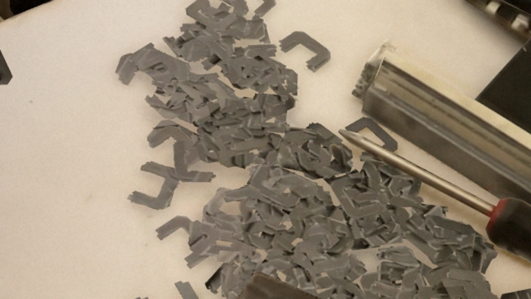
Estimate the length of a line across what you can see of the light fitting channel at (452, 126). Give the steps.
Real size: about 3.6 cm
Edges: (433, 156), (471, 98)
Size in pixels = sqrt((471 - 433)^2 + (156 - 98)^2) = 69 px
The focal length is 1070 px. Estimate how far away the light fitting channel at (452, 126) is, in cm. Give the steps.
Distance = focal length * real size / size in pixels = 1070 * 3.6 / 69 = 55.8 cm
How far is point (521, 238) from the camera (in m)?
0.50
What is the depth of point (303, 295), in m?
0.37
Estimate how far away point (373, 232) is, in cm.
49.6
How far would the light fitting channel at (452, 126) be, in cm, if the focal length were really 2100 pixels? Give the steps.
Distance = focal length * real size / size in pixels = 2100 * 3.6 / 69 = 109.6 cm
